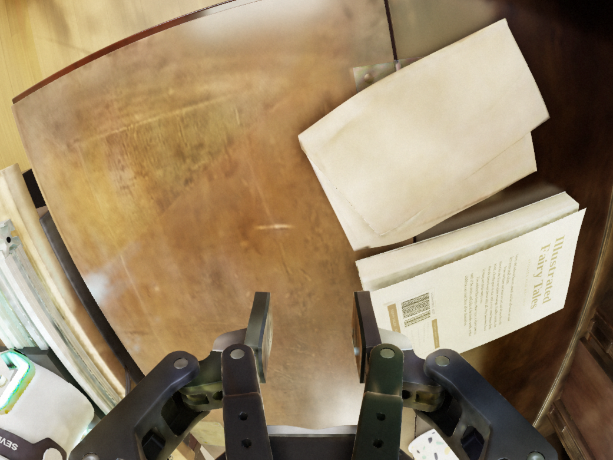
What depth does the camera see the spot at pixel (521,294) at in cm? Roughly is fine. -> 28
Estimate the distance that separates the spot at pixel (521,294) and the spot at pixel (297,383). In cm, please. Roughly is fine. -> 25
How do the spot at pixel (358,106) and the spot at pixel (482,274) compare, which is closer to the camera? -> spot at pixel (358,106)
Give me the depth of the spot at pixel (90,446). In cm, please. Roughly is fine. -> 7
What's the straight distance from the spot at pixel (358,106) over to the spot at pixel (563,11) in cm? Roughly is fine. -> 19
